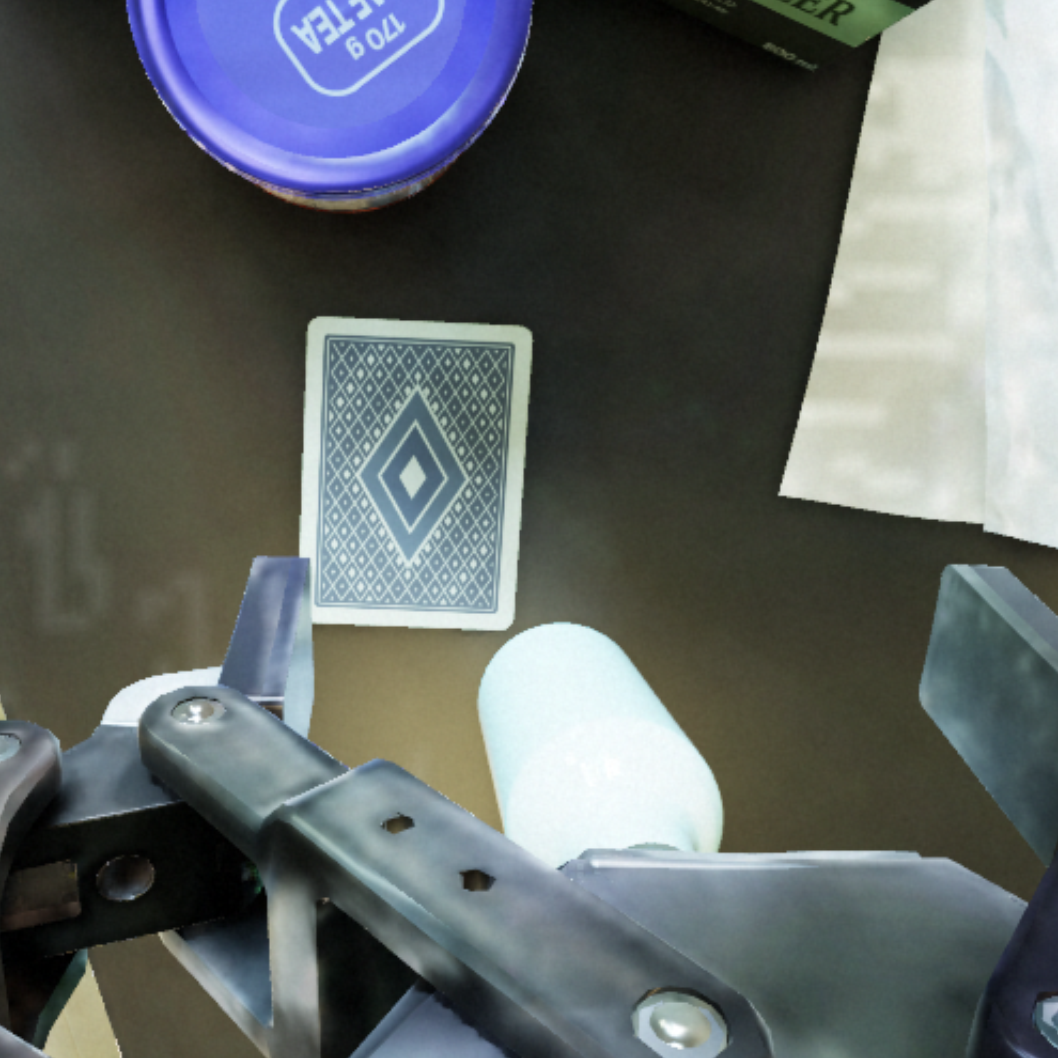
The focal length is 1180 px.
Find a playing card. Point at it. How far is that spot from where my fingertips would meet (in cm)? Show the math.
Where the fingertips would meet: pixel (607, 588), depth ~ 17.3 cm
Playing card: pixel (402, 467), depth ~ 33.9 cm
Forward = object depth - fingertip depth = 33.9 - 17.3 = 16.6 cm
Right of the fingertips ~ -3.2 cm
Down from the fingertips ~ -3.1 cm
Straight-line distance = sqrt(forward**2 + right**2 + down**2) = sqrt(16.6**2 + (-3.2)**2 + (-3.1)**2) = 17.2 cm
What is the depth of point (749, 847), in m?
0.36
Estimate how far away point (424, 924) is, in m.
0.08
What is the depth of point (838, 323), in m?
0.33
